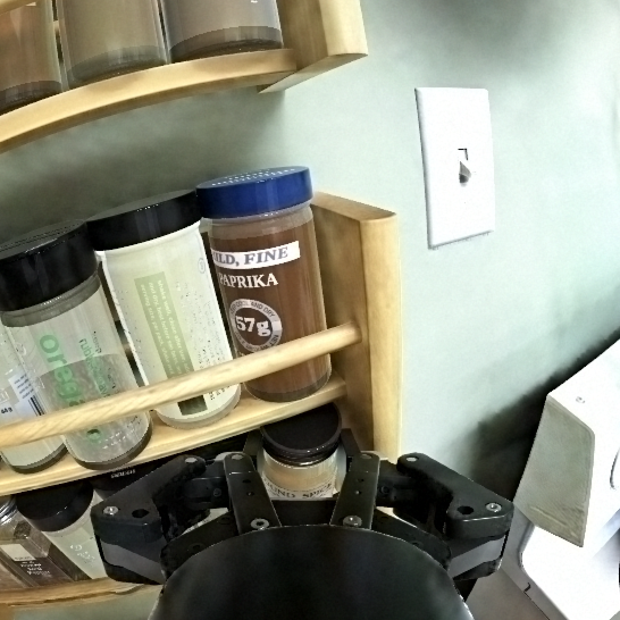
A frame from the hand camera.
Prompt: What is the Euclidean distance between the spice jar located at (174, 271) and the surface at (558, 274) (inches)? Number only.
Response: 14.9

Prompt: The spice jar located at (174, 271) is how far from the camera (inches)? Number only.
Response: 5.8

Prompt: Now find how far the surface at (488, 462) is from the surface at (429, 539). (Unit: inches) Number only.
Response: 16.6

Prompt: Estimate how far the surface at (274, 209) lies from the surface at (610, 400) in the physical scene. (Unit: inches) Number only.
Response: 12.3

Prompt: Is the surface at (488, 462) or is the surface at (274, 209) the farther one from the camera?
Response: surface at (488, 462)

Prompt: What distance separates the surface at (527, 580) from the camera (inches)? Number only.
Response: 13.0

